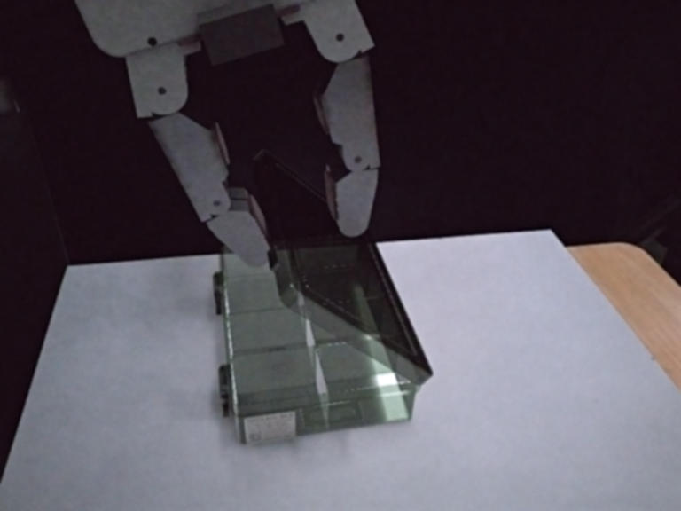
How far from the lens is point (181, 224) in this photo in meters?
1.694

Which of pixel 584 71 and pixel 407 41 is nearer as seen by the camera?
pixel 407 41

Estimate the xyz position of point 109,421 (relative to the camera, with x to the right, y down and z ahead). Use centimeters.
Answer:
(-16.7, 12.1, 45.7)

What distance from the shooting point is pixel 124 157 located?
1.503 metres

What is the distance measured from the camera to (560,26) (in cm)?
140.7

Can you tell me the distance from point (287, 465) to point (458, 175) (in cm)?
128.4

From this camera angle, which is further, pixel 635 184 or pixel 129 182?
pixel 635 184

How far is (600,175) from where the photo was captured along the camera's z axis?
1.607 m

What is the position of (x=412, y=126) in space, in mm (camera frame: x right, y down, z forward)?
(172, -308, 1504)

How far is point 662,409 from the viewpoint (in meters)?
0.476

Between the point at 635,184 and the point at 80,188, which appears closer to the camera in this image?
the point at 80,188

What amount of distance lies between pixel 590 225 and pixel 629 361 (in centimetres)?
125.9

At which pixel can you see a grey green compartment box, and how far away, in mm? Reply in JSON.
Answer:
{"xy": [373, 372], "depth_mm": 493}

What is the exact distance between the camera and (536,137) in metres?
1.549

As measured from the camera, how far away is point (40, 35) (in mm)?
1295

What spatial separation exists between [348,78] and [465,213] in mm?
1350

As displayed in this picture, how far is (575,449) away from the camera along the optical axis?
445 millimetres

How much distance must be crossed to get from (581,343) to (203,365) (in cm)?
31.6
